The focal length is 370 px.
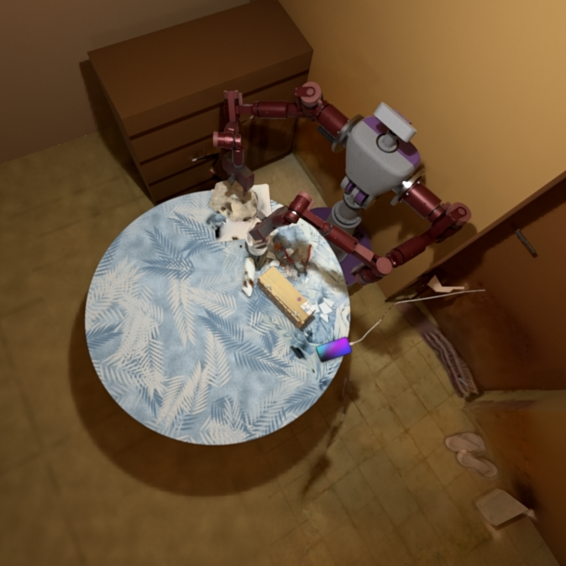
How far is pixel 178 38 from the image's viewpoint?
192.9 cm

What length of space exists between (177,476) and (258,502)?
0.482 metres

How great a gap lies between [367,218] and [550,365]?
1.242 meters

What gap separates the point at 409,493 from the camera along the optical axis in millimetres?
2178

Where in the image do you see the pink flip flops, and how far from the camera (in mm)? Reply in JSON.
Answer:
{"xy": [471, 441], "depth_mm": 2301}

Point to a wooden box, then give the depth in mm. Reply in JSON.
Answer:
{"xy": [295, 308], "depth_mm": 1585}

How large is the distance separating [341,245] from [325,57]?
1302 mm

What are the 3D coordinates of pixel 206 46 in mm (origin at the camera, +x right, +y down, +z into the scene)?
(-402, -1252, 1936)

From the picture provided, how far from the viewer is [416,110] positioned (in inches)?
62.32

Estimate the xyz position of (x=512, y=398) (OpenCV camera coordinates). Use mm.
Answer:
(1297, 655, 2073)

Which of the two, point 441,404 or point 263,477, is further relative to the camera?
point 441,404

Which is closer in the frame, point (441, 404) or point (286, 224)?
point (286, 224)

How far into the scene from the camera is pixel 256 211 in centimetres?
181.2

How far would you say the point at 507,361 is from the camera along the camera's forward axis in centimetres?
209.2

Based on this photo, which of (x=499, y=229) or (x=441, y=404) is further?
(x=441, y=404)

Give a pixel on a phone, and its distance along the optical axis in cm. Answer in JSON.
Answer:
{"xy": [322, 350], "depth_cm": 163.6}

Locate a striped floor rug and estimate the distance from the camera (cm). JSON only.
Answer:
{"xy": [463, 377], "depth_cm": 241.8}

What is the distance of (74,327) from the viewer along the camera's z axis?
225.3 cm

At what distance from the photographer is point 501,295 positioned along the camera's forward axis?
191.6 cm

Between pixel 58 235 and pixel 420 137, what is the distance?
2268mm

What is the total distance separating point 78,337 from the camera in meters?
2.238
